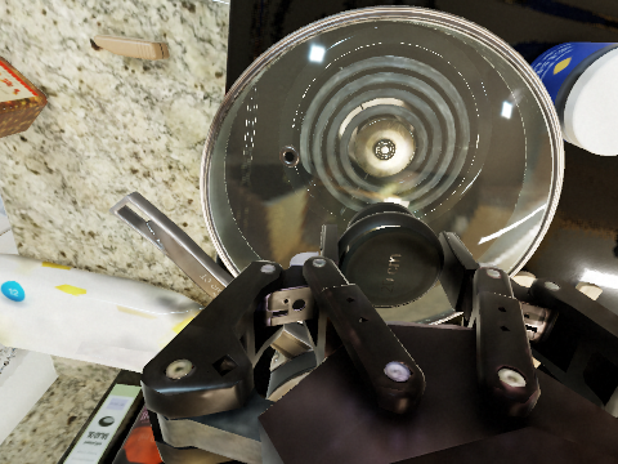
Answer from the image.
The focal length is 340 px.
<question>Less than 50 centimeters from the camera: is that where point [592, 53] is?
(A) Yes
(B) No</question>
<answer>(A)</answer>
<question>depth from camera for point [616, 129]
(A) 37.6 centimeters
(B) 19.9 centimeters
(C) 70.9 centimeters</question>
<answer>(B)</answer>
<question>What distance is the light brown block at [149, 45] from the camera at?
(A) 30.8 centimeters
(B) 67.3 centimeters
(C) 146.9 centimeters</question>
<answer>(A)</answer>
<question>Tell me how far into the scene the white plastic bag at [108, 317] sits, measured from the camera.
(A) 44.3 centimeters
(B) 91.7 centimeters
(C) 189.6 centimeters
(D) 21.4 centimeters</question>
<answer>(A)</answer>
